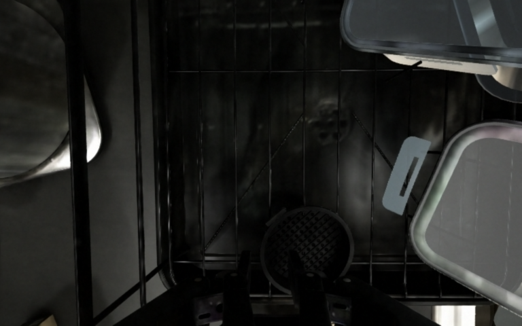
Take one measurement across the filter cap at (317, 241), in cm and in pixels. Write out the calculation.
True span ≈ 7.0 cm
Edge pixels: (259, 258), (351, 232)
Span in the image = √((351 − 259)² + (258 − 232)²) = 96 px
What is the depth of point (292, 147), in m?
0.23
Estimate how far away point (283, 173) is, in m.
0.23
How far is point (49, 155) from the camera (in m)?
0.22
